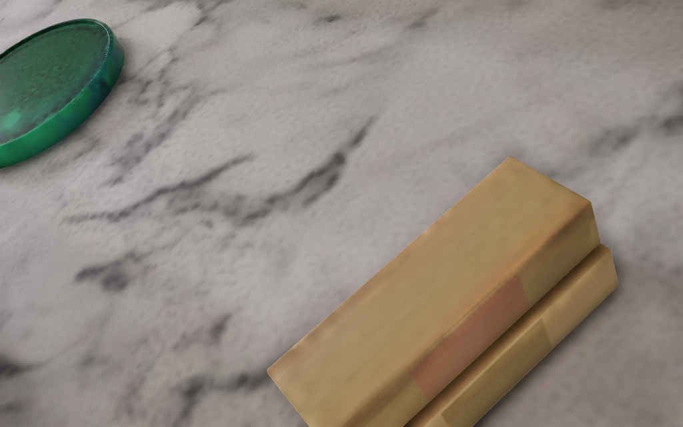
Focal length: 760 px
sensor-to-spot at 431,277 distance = 6 inches
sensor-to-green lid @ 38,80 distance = 14 inches
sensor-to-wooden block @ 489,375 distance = 6 inches
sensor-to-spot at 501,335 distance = 6 inches
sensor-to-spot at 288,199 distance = 10 inches
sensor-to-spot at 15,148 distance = 12 inches
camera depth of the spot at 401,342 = 6 inches
